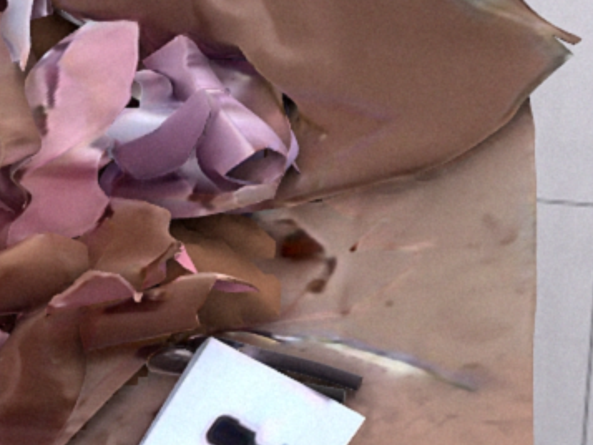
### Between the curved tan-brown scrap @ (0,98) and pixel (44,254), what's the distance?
~129 mm.

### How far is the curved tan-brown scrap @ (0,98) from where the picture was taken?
~961 mm.

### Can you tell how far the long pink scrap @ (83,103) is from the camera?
~993 mm.

